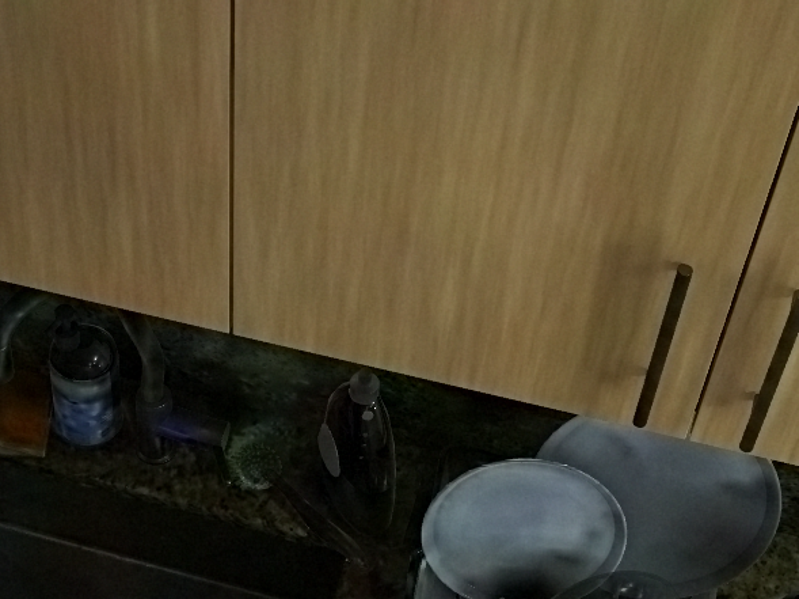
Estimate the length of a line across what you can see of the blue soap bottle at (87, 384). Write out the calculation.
Actual span: about 8.0 cm
Edges: (51, 387), (120, 382)
Span in pixels = sqrt((120 - 51)^2 + (387 - 382)^2) = 69 px
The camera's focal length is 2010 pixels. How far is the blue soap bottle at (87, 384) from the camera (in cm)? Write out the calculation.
Depth = focal length * actual span / span in pixels = 2010 * 8.0 / 69 = 233.0 cm
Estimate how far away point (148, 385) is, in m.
2.275
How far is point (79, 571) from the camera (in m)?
2.481
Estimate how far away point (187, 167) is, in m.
1.620
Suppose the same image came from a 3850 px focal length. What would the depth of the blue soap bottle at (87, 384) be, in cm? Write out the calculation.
Depth = focal length * actual span / span in pixels = 3850 * 8.0 / 69 = 446.4 cm
